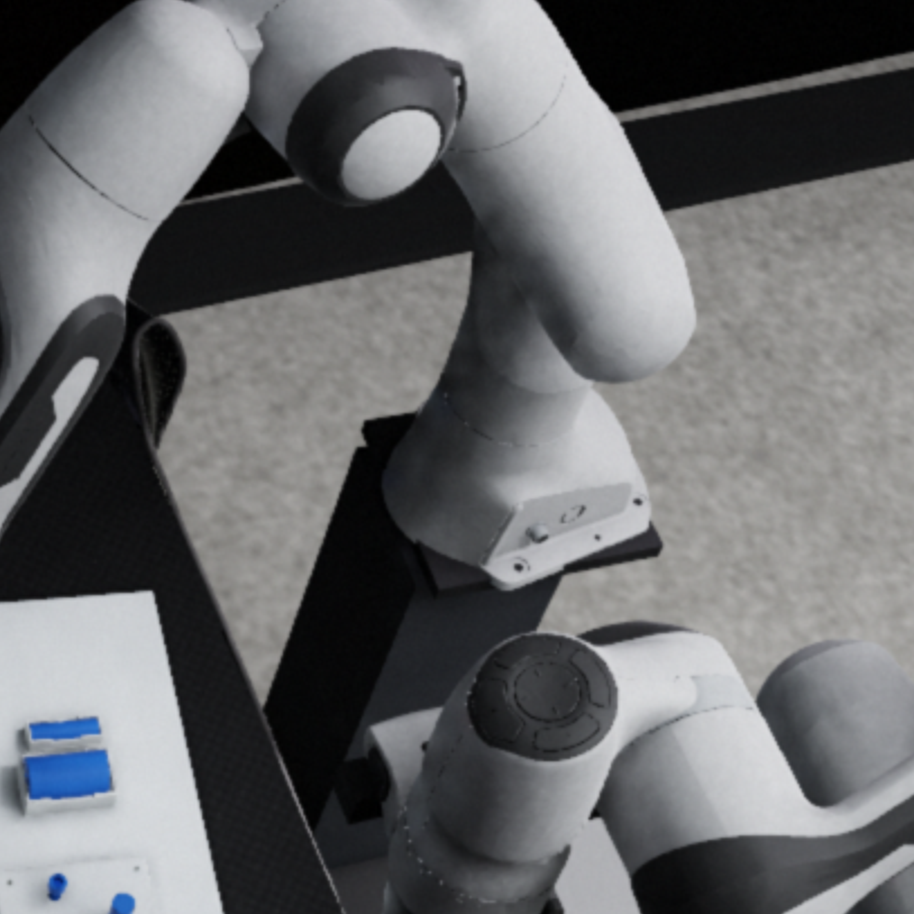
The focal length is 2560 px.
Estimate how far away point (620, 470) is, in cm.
204.3
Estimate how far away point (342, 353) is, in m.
3.211
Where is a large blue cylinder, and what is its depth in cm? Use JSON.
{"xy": [43, 782], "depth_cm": 180.9}
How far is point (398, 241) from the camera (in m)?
3.324
